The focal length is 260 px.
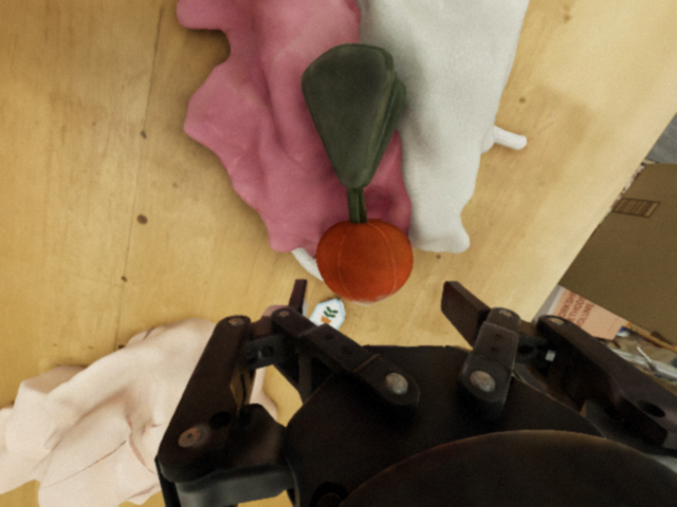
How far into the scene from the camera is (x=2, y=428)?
0.30 meters

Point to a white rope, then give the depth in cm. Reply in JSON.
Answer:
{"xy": [519, 143], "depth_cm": 23.3}

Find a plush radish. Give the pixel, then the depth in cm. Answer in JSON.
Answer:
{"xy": [359, 101], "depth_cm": 15.5}

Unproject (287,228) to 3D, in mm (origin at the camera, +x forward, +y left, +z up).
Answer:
(219, 44, 21)

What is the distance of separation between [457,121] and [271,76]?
13.3cm

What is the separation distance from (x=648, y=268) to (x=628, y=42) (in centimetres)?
52.1

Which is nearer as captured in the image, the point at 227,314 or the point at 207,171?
the point at 207,171

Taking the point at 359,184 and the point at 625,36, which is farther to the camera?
the point at 625,36

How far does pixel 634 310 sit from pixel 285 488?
2.485 ft

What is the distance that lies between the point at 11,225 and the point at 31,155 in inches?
2.91

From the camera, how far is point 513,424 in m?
0.07

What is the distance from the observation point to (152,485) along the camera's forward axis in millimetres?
238

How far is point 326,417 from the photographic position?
67 millimetres

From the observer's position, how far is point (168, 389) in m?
0.22

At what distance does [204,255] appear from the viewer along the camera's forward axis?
26.2 cm

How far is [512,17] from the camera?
159mm

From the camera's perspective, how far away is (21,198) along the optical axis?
0.23m

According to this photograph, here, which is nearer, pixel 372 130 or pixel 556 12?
pixel 372 130

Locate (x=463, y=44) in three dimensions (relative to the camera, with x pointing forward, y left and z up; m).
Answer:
(0.157, -0.077, 0.128)
